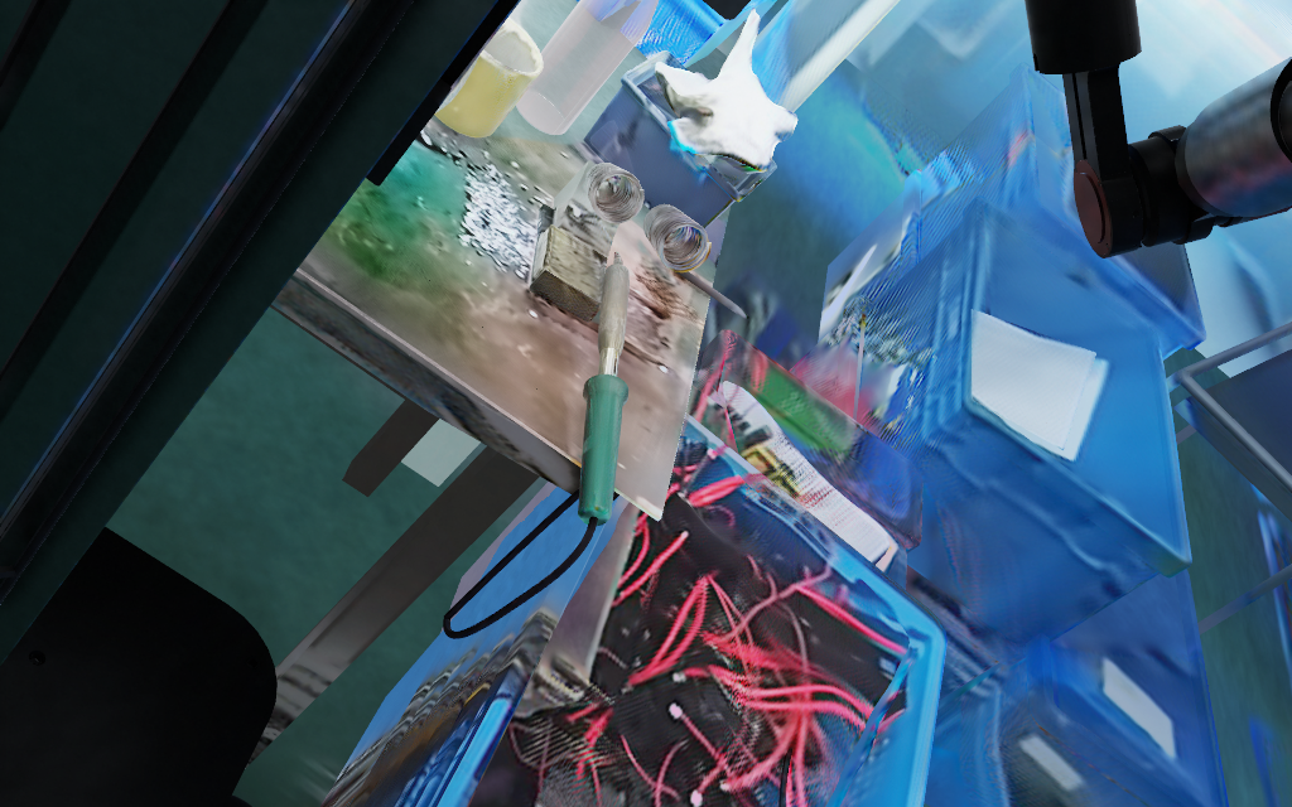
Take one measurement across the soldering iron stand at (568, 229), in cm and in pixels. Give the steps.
True size ≈ 6.1 cm
Endpoints: (537, 217), (610, 247)
Apparent size = √((610 - 537)² + (247 - 217)²) = 79 px
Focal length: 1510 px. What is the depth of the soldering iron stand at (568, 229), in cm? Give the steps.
Distance = focal length × true size / apparent size = 1510 × 6.1 / 79 = 116.6 cm
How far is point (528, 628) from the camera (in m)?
1.175
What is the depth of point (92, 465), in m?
0.577
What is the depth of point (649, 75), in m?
1.319
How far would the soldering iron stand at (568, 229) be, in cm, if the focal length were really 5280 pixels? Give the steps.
Distance = focal length × true size / apparent size = 5280 × 6.1 / 79 = 407.7 cm
